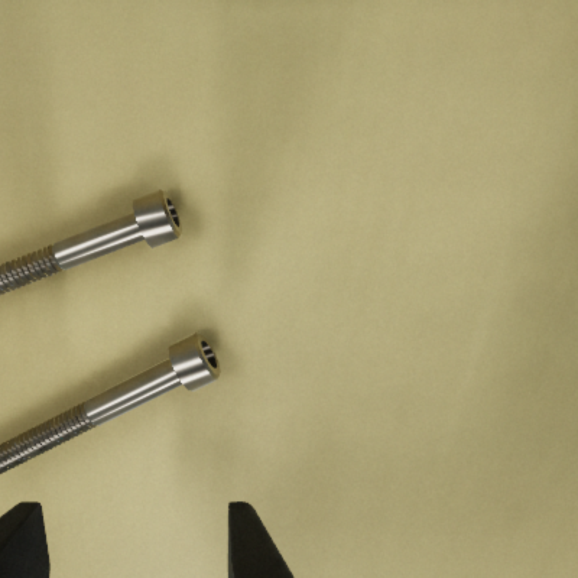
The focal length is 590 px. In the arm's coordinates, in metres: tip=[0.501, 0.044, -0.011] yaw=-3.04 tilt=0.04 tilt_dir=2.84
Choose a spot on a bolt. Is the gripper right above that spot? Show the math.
Bolt: pixel (106, 239)
Going straight down, the gripper lands at: (152, 408)
Error right in the picture ≈ -0.005 m
Error up in the picture ≈ 0.037 m
Picture right, in the arm's axes = (cos(yaw), sin(yaw)) = (cos(-3.04), sin(-3.04)) = (-0.995, -0.101)
Picture up, in the arm's axes = (-sin(yaw), cos(yaw)) = (0.101, -0.995)
Move = error right × picture right + error up × picture up = -0.005 × (-0.995, -0.101) + 0.037 × (0.101, -0.995) = (0.009, -0.036) m
New position = tip + move = (0.501, 0.044) + (0.009, -0.036) = (0.510, 0.008) m
Length of the move = √(0.009² + (-0.036)²) = 0.037 m
Lined up (within 0.02 m)? 0.037 ≥ 0.02, so no
